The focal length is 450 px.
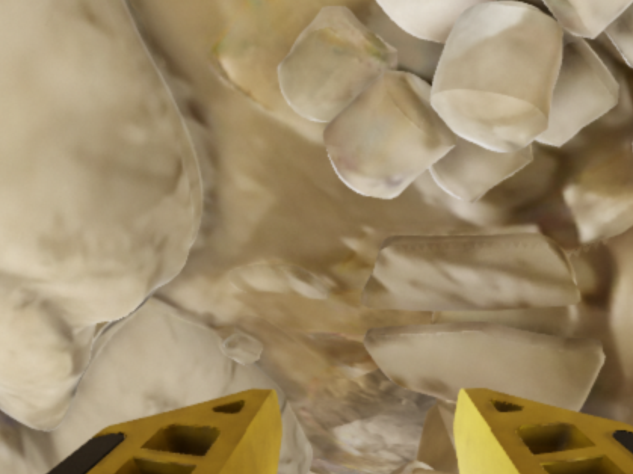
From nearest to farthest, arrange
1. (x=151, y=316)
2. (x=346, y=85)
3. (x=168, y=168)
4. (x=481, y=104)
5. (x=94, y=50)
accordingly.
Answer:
(x=481, y=104), (x=346, y=85), (x=94, y=50), (x=168, y=168), (x=151, y=316)

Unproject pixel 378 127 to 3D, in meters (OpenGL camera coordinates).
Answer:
(0.022, 0.040, -0.159)

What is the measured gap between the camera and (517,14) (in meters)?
0.123

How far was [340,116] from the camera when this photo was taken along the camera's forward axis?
0.174m

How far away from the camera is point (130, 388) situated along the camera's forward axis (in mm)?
323

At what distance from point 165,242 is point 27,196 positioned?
0.091 m

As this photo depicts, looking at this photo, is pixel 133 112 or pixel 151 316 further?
pixel 151 316

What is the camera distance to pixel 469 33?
0.430ft

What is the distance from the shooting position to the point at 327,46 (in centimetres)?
16.6

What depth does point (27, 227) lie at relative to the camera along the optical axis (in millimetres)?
178

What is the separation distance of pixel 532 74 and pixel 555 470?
0.372 ft

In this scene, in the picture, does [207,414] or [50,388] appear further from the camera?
[50,388]

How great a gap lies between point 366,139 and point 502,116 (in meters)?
0.052

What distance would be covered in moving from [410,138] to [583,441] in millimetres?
119

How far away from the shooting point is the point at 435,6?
142 millimetres

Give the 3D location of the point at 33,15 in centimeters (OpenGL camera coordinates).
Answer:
(-15.0, 11.3, -18.5)

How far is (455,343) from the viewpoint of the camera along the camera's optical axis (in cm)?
23.5
